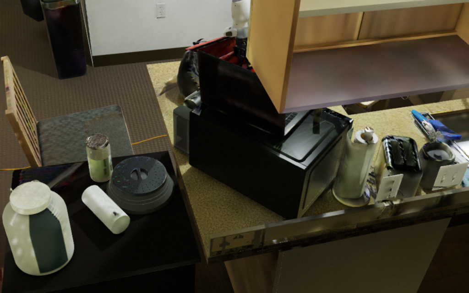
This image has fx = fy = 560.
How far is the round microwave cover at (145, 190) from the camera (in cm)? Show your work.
Physical size ≈ 24.7 cm
Edges: (118, 163), (162, 207)
Size in pixels = √((162 − 118)² + (207 − 163)²) = 62 px
Distance = focal length × physical size ÷ size in pixels = 560 × 24.7 ÷ 62 = 223.1 cm
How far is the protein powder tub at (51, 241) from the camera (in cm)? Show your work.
Physical size ≈ 19.3 cm
Edges: (9, 243), (70, 227)
Size in pixels = √((70 − 9)² + (243 − 227)²) = 63 px
Distance = focal length × physical size ÷ size in pixels = 560 × 19.3 ÷ 63 = 171.6 cm
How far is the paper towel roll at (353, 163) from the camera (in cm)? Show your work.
Physical size ≈ 11.4 cm
Edges: (340, 160), (370, 167)
Size in pixels = √((370 − 340)² + (167 − 160)²) = 31 px
Distance = focal length × physical size ÷ size in pixels = 560 × 11.4 ÷ 31 = 205.9 cm
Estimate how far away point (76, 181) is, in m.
2.21
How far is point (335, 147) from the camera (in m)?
2.06
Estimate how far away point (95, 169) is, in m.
2.17
